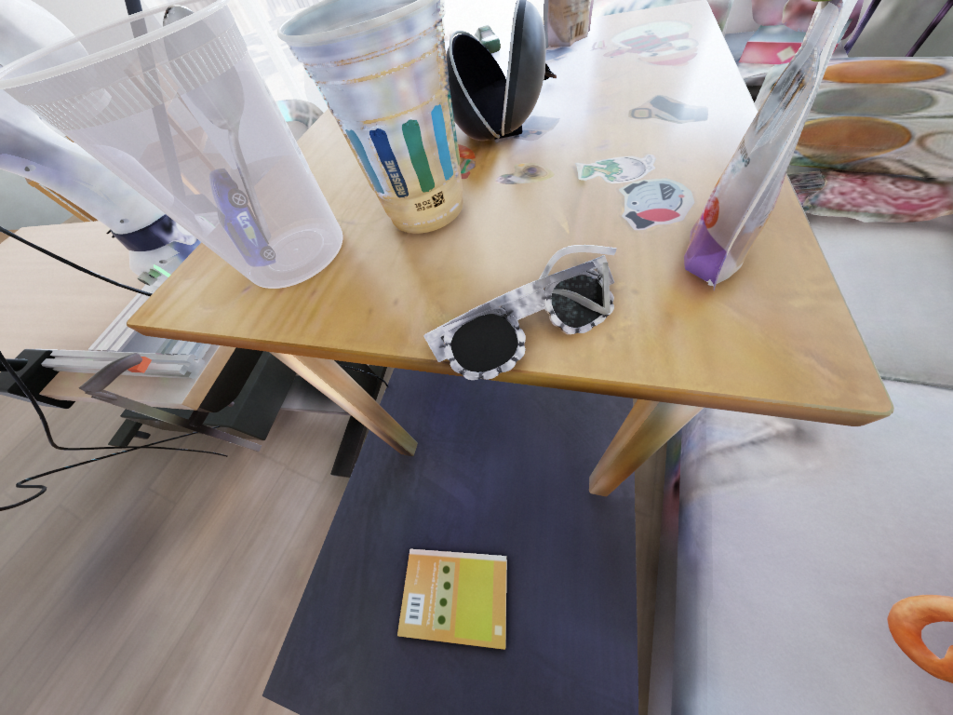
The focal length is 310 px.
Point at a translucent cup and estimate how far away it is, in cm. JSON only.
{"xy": [144, 132], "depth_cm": 14.7}
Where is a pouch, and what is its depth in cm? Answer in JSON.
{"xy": [724, 252], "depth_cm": 16.6}
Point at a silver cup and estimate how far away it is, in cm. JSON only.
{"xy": [401, 117], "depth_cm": 18.1}
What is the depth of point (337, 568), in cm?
61.5
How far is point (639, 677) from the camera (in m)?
0.75
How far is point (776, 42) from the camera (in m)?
1.04
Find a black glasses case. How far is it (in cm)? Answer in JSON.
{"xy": [478, 98], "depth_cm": 35.5}
